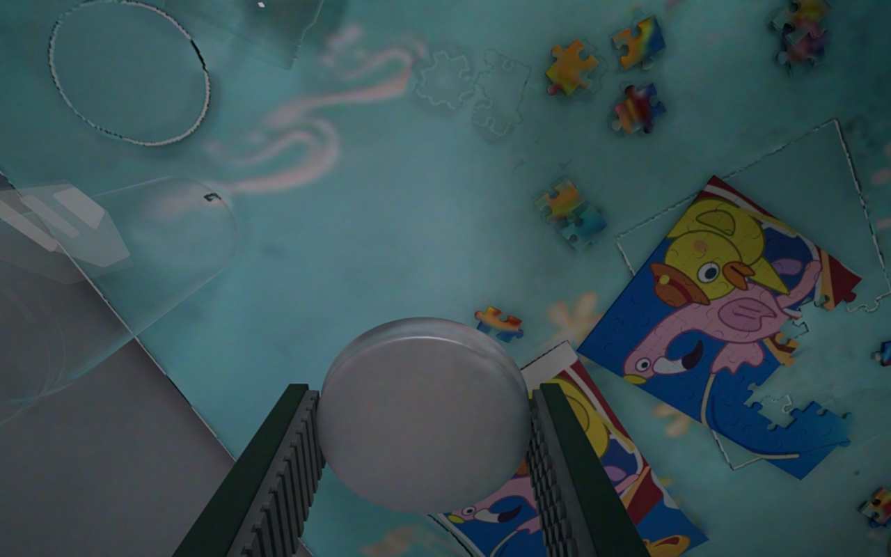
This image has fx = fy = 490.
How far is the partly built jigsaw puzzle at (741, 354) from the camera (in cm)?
23.6
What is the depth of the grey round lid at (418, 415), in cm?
11.7
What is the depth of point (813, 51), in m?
0.197
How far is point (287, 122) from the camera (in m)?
0.209
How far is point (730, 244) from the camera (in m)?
0.224
